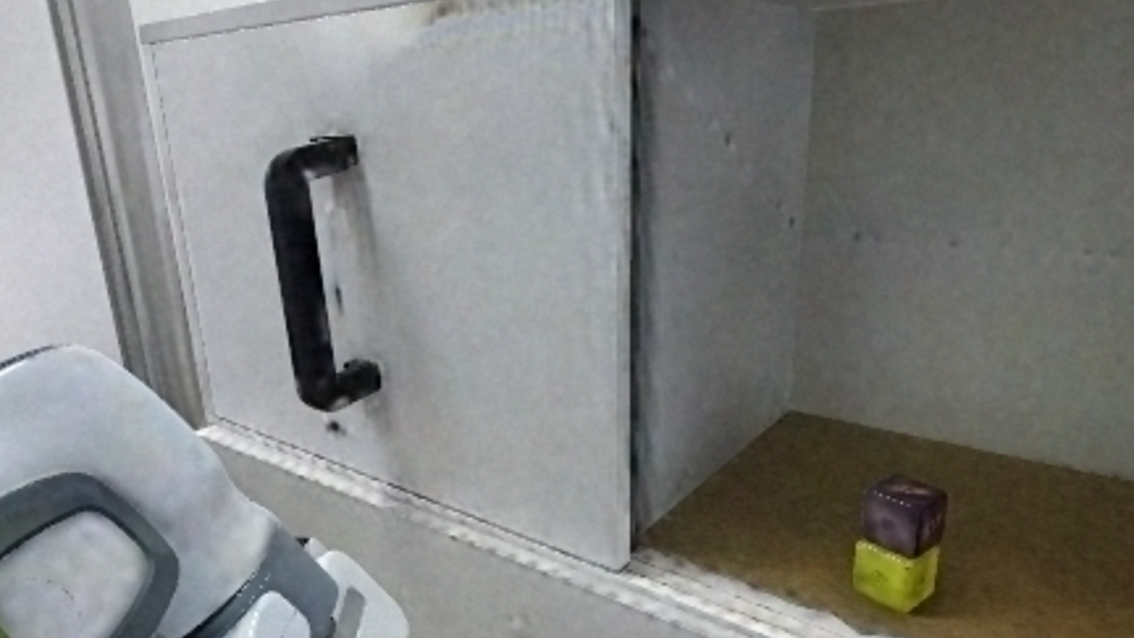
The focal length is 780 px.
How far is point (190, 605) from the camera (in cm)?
32.8
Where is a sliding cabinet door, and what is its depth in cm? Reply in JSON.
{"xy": [410, 250], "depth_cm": 56.8}
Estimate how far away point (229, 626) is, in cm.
33.3
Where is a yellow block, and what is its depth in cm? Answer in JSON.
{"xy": [909, 589], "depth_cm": 46.2}
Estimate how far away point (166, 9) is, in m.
1.332
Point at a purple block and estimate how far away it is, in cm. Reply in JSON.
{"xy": [914, 505], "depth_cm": 45.0}
